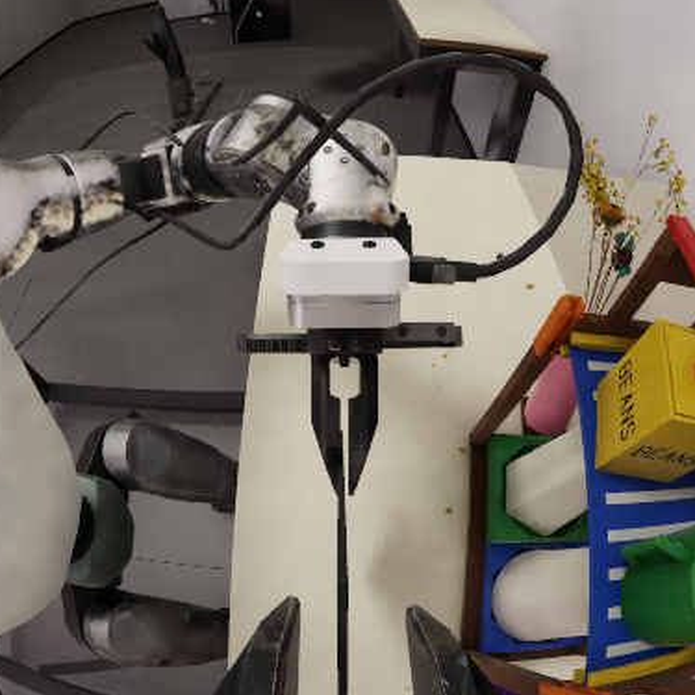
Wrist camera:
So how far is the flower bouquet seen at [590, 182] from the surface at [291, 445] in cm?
39.1 centimetres
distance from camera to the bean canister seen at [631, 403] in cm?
17.5 centimetres
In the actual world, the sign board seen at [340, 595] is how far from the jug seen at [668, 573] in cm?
14.2 centimetres
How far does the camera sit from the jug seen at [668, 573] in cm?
13.0 centimetres
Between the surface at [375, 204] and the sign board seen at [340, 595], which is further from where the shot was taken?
the surface at [375, 204]
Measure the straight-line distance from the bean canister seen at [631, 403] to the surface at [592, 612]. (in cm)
10.3 centimetres
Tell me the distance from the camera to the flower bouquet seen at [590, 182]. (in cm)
36.0 centimetres
